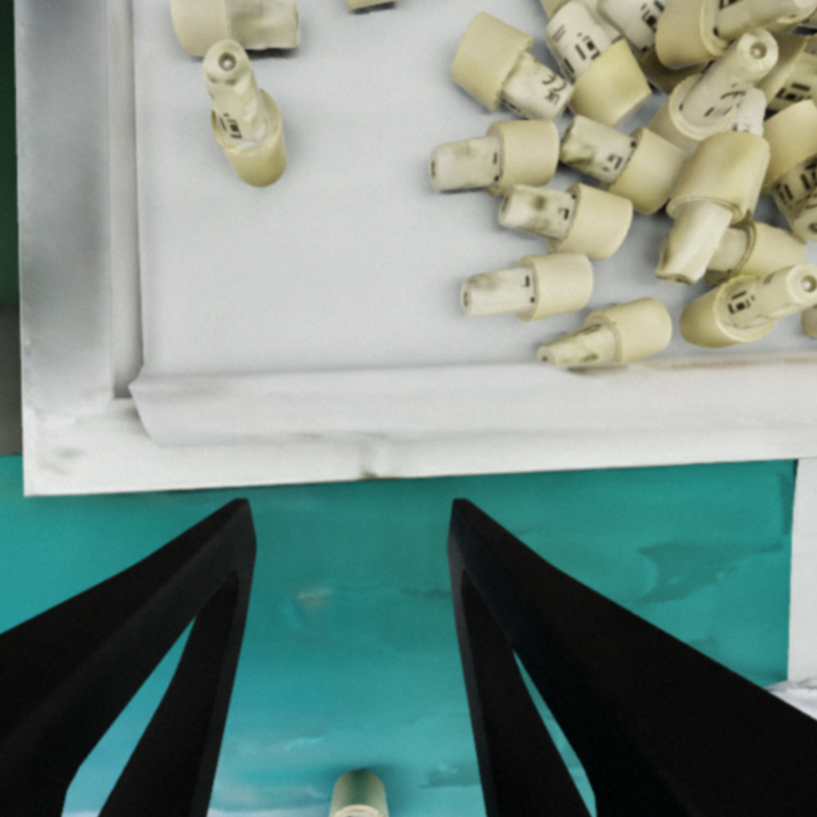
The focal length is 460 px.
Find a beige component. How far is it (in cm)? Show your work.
Location: (716, 168)
Edges: (674, 190), (738, 222)
Size in the image = √((738 − 674)² + (222 − 190)²) = 72 px
True size ≈ 2.2 cm
Depth = focal length × true size / size in the image = 460 × 2.2 / 72 = 14.1 cm
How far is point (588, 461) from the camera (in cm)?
15.0
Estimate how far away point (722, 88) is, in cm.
13.5
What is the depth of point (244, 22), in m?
0.15
